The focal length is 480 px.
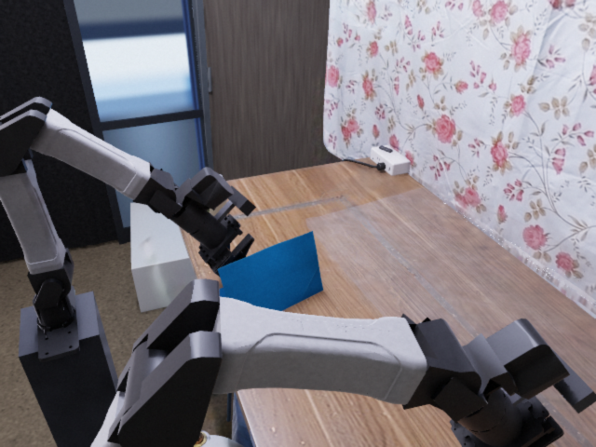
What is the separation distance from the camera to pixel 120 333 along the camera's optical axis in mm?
2096

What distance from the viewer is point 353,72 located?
1.608 metres

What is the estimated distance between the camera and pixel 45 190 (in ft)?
7.821

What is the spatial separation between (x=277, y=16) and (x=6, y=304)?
1.907 meters

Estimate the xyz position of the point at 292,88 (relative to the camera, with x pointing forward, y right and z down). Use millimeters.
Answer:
(2650, -28, -746)

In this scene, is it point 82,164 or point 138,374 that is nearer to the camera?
point 138,374

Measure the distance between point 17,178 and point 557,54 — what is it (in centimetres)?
102.3

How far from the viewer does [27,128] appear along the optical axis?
28.17 inches

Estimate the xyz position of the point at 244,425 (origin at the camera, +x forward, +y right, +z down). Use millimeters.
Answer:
(1405, -156, 588)

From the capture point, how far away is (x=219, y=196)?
885 millimetres

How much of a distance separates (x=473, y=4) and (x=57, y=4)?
172.9 cm

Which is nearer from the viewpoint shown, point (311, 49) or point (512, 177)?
point (512, 177)

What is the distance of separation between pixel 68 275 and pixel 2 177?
0.216 m

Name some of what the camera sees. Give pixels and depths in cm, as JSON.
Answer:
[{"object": "white power strip", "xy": [391, 163], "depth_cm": 149.4}]

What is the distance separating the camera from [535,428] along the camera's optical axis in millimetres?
517

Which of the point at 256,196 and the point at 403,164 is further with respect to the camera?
the point at 403,164

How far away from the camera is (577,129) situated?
38.25 inches

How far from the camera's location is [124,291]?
2330 millimetres
